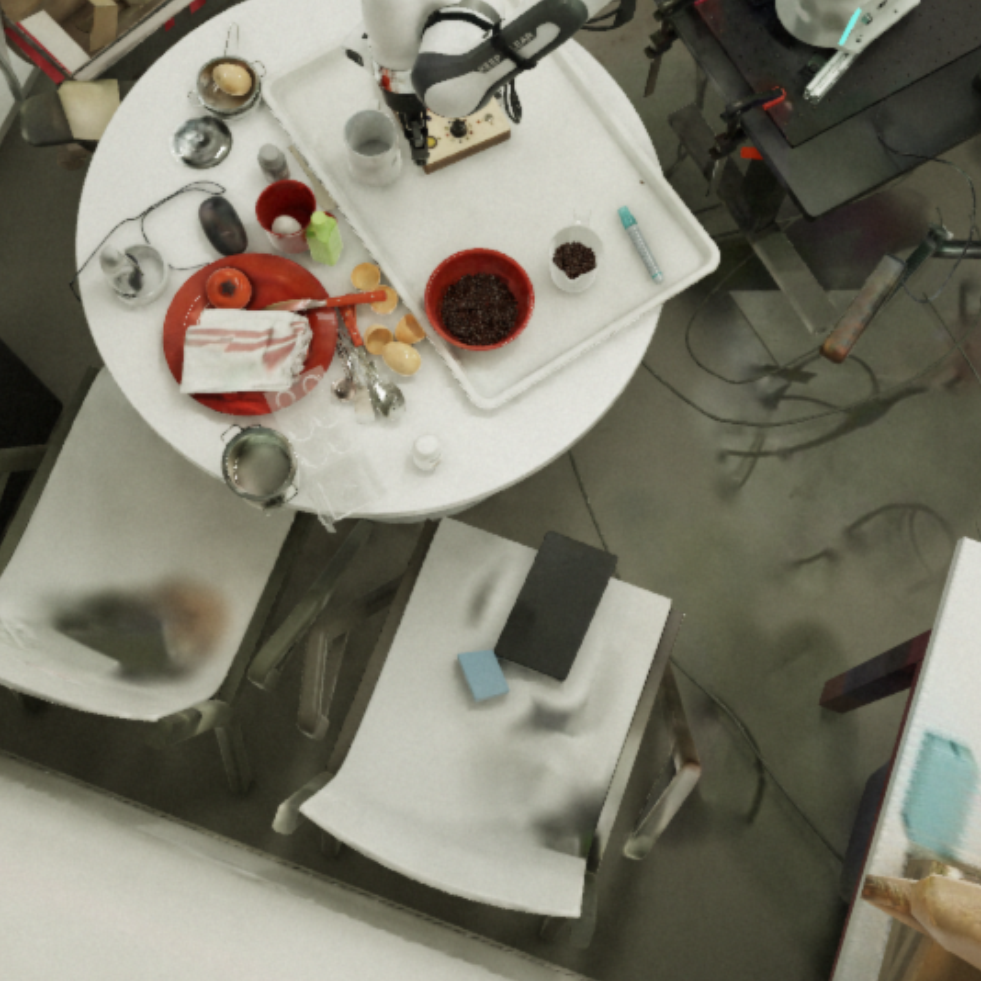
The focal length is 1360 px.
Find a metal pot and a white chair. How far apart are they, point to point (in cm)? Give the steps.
Metal pot: pixel (254, 469), depth ≈ 193.9 cm
White chair: pixel (439, 812), depth ≈ 210.9 cm
Offset in the image plane ≈ 59.0 cm
Depth offset = 210.9 - 193.9 = 17.0 cm
Straight-line distance = √(offset in the image plane² + depth offset²) = √(59.0² + 17.0²) = 61.4 cm
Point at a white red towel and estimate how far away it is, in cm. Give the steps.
Location: (236, 355)
Edges: (183, 355), (297, 355)
Size in pixels = 297 - 183 = 114 px
True size ≈ 16.3 cm
Distance = focal length · true size / size in pixels = 1360 · 16.3 / 114 = 194.5 cm
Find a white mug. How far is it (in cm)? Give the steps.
Location: (372, 158)
Edges: (365, 110), (380, 187)
Size in pixels = √((380 - 365)² + (187 - 110)²) = 78 px
True size ≈ 11.8 cm
Distance = focal length · true size / size in pixels = 1360 · 11.8 / 78 = 205.7 cm
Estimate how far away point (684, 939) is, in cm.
252.9
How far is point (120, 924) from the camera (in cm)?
105.8
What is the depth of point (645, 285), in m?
2.095
